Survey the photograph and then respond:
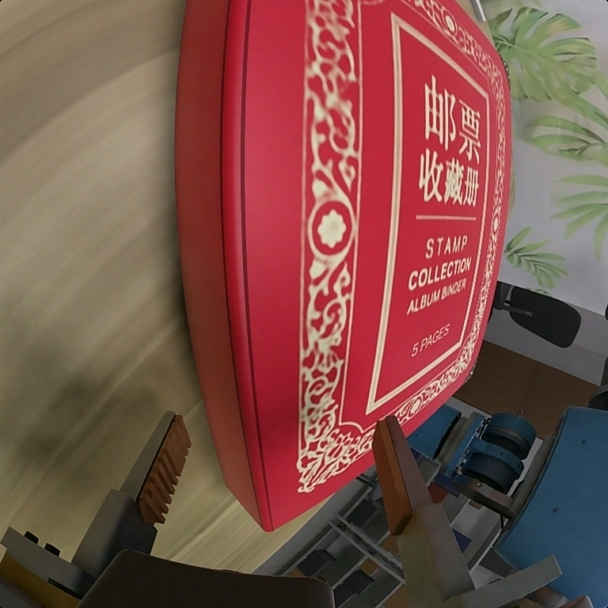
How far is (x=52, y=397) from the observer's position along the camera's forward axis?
0.089 metres

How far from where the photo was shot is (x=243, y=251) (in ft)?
0.258

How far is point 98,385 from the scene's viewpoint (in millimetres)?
103

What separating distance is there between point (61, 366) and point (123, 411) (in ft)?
0.122

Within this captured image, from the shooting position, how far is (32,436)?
0.273 feet

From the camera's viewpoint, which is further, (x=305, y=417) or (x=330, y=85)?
(x=305, y=417)

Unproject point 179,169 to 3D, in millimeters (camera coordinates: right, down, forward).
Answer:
(-46, -50, 94)

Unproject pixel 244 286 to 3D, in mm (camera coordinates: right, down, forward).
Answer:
(-17, -5, 82)

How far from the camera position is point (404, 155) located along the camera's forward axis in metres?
0.107

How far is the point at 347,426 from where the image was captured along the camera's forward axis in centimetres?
14.2

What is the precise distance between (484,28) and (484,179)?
0.381m

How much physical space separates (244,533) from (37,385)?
219 millimetres

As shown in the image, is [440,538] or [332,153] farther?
[332,153]

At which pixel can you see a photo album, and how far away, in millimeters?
[403,108], 99 millimeters

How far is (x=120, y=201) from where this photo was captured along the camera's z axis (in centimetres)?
9.2

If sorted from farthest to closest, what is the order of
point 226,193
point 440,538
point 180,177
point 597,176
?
point 597,176
point 180,177
point 226,193
point 440,538

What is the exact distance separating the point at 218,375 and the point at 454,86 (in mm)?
188

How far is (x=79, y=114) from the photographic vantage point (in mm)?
69
